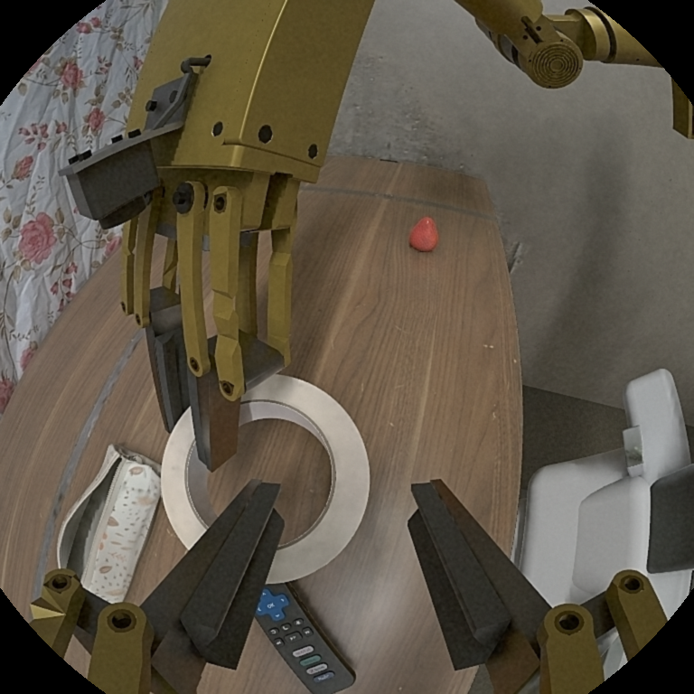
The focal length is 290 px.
Operator: I want to know the distance between the gripper fingertips and the black tv remote. No need to be exact. Spell it out.
Robot: Sixteen centimetres.
Operator: Point the gripper at the surface at x=176, y=419: going by the camera picture, up or down?
Robot: Up.
Operator: how should the end effector move to reach the red strawberry, relative to itself
No need to be exact. Spell it out.
Robot: Eleven centimetres to the right, then twenty-one centimetres up, then twenty-eight centimetres forward.
Operator: From the jaws, how far left or right is the cream tape roll near x=263, y=402? No need to be exact. Spell it out.
Robot: Five centimetres to the left.
Operator: What's the distance between the gripper's fingertips and the surface at x=305, y=482? No need to be exact. Spell it out.
Robot: Fourteen centimetres.
